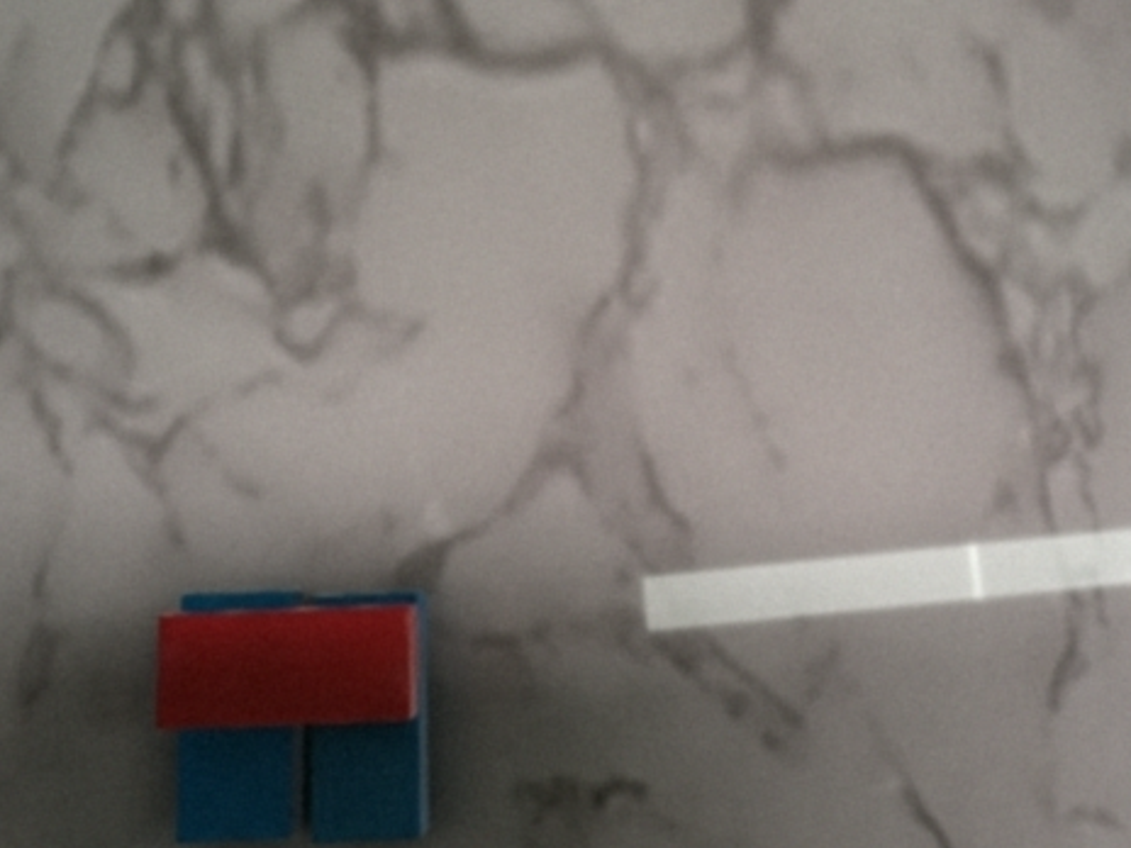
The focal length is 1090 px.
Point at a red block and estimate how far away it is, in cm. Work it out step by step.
Pixel: (320, 676)
Edges: (158, 671), (418, 661)
Size in the image = √((418 − 158)² + (671 − 661)²) = 260 px
Real size ≈ 4.4 cm
Distance from the camera = focal length × real size / size in the image = 1090 × 4.4 / 260 = 18.4 cm
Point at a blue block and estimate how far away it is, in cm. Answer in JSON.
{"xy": [371, 771], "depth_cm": 19.3}
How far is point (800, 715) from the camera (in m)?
0.20
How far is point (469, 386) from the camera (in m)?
0.21
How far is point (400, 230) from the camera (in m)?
0.21
